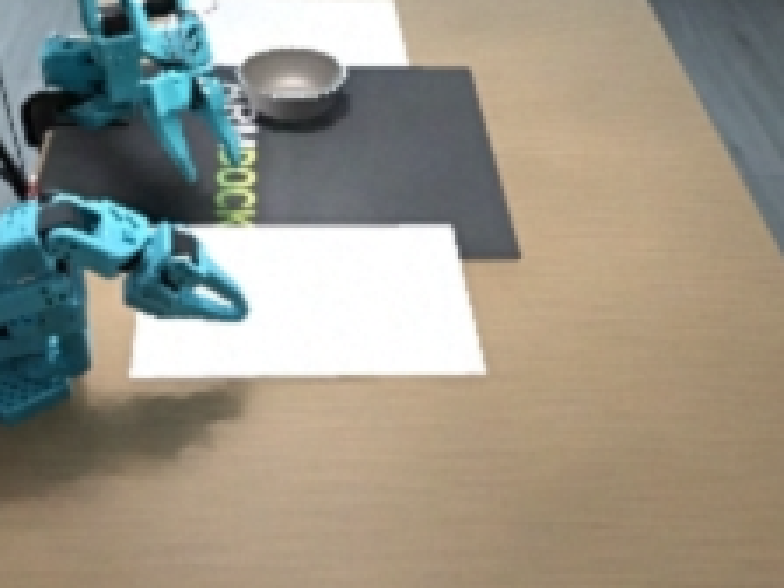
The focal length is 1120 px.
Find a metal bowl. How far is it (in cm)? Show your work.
Pixel: (292, 89)
Endpoints: (241, 82), (343, 82)
Apparent size = 343 − 241 = 102 px
Physical size ≈ 11.6 cm
Depth = focal length × physical size ÷ apparent size = 1120 × 11.6 ÷ 102 = 127.4 cm
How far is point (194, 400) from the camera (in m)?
0.912
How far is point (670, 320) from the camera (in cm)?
101.4
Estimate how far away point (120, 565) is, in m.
0.782
